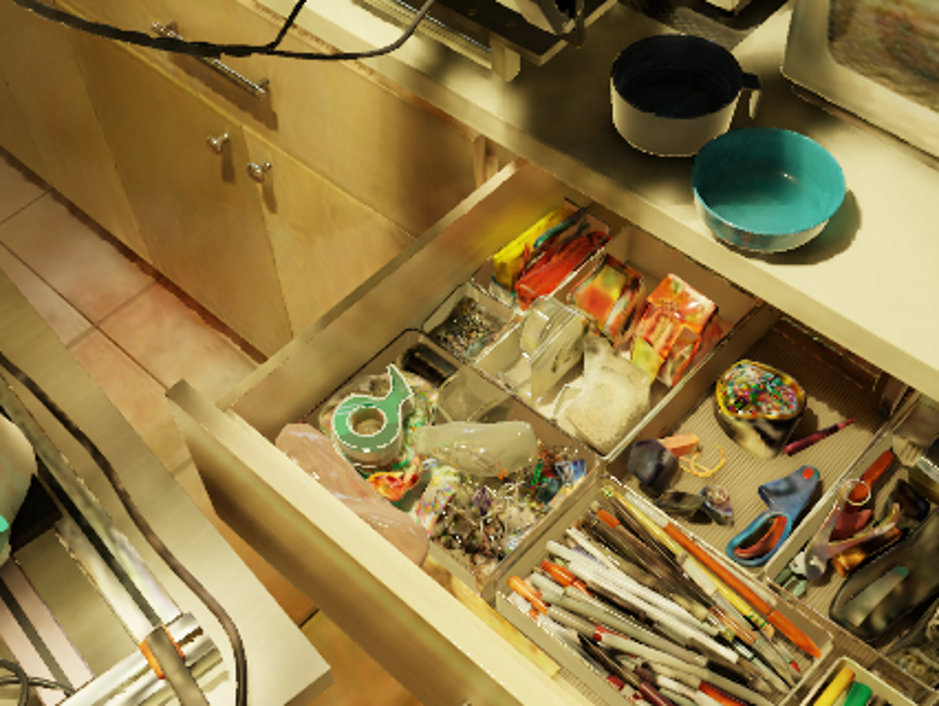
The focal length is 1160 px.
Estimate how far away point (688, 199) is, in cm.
94.3
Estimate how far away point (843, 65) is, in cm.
93.1
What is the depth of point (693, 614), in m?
0.893
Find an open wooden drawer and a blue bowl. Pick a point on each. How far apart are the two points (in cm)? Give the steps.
Open wooden drawer: at (340, 561), depth ≈ 85.5 cm
Blue bowl: at (735, 197), depth ≈ 93.4 cm
Difference across the image ≈ 42.0 cm
Depth difference = 93.4 - 85.5 = 7.9 cm
Distance = √(difference across the image² + depth difference²) = √(42.0² + 7.9²) = 42.7 cm
